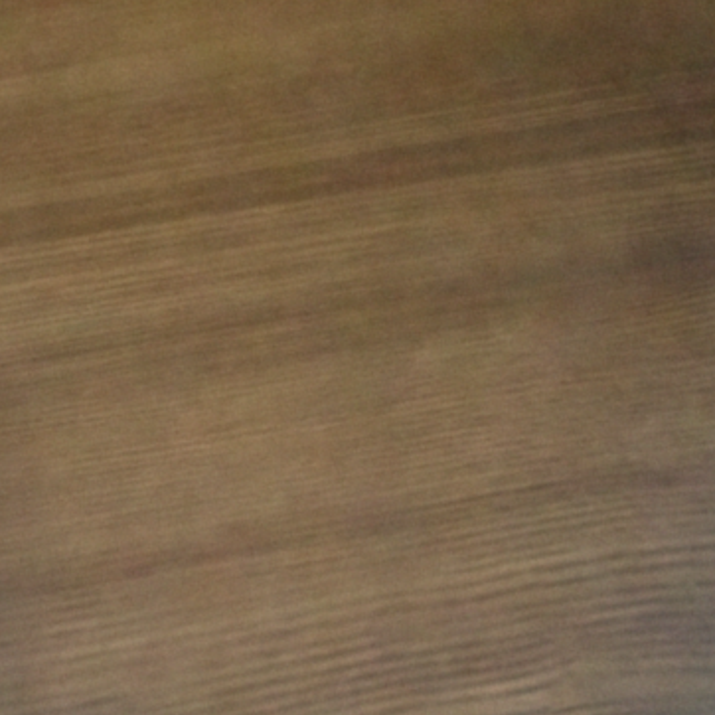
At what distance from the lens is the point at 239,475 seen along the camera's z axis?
0.289 metres

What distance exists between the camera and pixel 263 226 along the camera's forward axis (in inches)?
12.90

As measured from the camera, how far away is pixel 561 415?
0.977 ft

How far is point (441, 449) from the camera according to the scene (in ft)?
0.961

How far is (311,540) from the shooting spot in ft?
0.922

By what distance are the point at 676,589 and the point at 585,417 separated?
0.146 feet

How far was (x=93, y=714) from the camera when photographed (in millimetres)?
260

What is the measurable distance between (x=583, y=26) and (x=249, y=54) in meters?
0.102

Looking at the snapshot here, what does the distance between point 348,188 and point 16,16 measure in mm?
128

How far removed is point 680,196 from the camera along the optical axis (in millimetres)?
333

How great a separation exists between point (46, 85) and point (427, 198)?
0.122m

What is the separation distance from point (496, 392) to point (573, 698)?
0.073m

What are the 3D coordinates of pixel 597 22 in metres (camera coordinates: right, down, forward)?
(0.073, -0.102, 0.368)

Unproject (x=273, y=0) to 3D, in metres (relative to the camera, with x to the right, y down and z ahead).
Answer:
(-0.026, -0.113, 0.374)

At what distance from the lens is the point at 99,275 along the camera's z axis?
319 millimetres

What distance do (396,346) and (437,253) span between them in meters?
0.031

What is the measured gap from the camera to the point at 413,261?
32.2 cm

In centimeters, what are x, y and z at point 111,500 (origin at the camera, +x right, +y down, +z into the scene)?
(-5.8, 3.3, 28.6)
